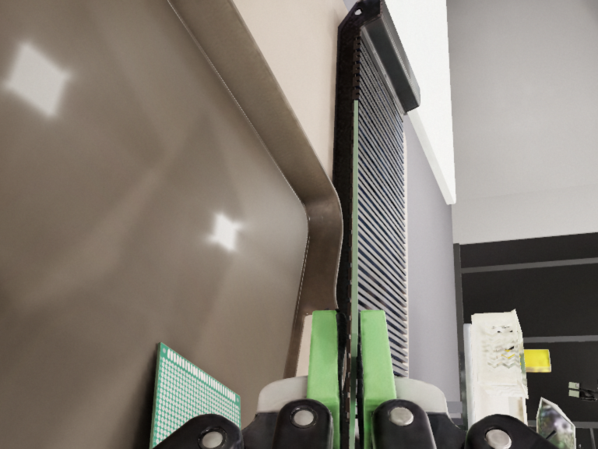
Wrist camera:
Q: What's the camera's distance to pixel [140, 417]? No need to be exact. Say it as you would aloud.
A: Twenty-four centimetres.
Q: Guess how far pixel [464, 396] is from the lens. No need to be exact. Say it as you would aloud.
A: One hundred fifty-two centimetres.
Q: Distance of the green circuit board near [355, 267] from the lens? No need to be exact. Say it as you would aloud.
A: Fifteen centimetres.
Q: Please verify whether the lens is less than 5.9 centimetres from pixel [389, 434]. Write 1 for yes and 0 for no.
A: 0
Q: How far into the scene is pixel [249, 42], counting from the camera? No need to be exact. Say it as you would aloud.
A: Thirty-three centimetres.
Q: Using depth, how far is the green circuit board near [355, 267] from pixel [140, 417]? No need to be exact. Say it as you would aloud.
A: Fifteen centimetres.
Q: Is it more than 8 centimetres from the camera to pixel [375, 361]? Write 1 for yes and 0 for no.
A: 1
